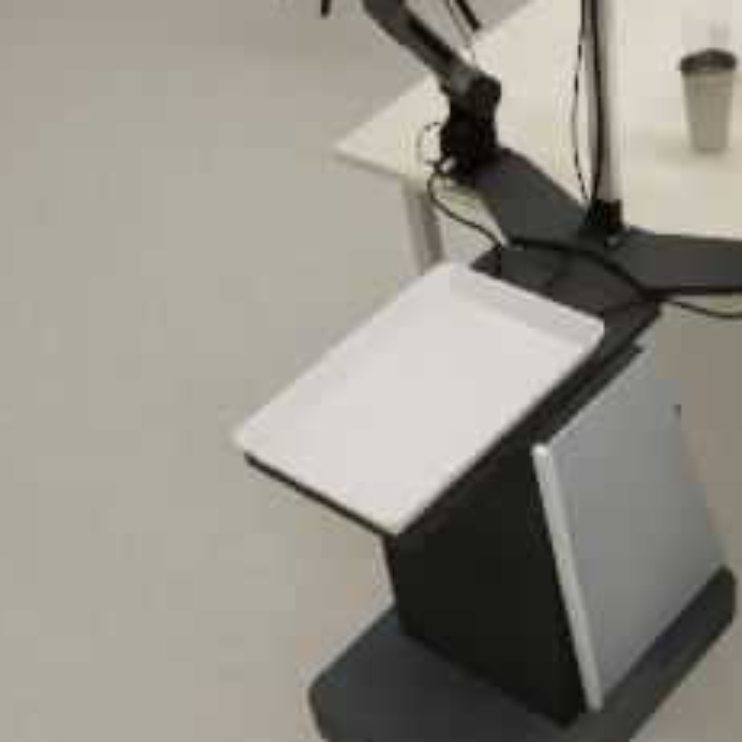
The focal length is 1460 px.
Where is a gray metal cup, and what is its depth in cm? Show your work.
Position in the image: (708, 126)
Edge pixels: (708, 48), (708, 157)
Apparent size = 157 - 48 = 109 px
Actual size: about 16.5 cm
Depth = focal length * actual size / apparent size = 1460 * 16.5 / 109 = 221.0 cm
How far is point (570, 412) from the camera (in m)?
1.981
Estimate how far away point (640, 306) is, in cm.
208.7
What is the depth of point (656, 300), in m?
2.070
